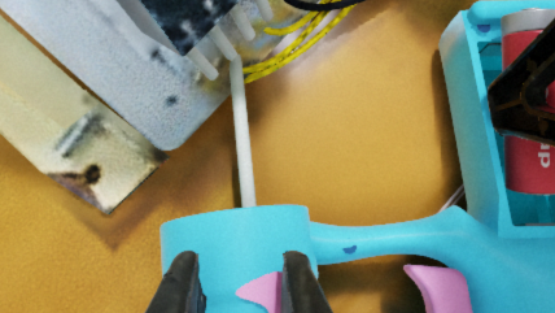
end effector lateral offset to the white relay panel at x=125, y=20: Left: 3.0 cm
forward gripper travel left to the white relay panel at x=125, y=20: 4.6 cm
